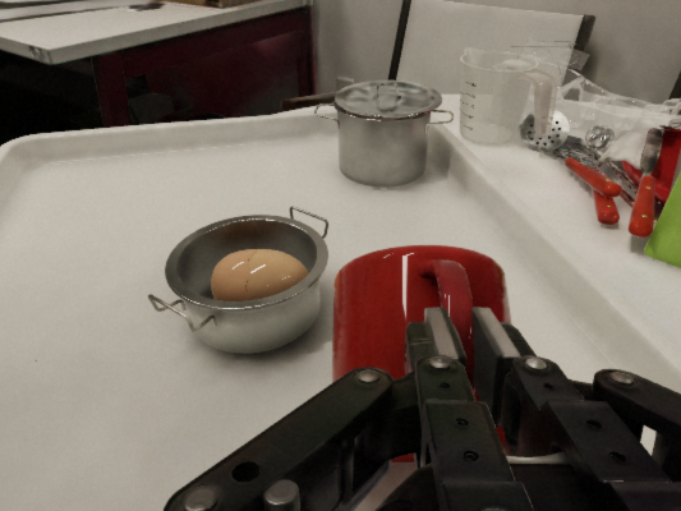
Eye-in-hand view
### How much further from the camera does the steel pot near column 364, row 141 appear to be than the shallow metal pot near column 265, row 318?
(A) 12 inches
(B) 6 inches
B

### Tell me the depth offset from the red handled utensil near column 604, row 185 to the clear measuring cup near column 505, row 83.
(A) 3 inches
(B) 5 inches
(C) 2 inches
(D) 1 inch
A

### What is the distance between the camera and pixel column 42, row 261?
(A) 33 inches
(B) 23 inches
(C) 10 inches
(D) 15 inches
D

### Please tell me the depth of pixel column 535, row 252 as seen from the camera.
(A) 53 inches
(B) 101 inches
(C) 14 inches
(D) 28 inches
C

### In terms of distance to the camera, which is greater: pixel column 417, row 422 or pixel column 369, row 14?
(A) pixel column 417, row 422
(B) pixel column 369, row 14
B

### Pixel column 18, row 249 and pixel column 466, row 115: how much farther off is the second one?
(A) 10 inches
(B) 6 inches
B

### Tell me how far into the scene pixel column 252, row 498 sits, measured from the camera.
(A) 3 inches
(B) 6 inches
A

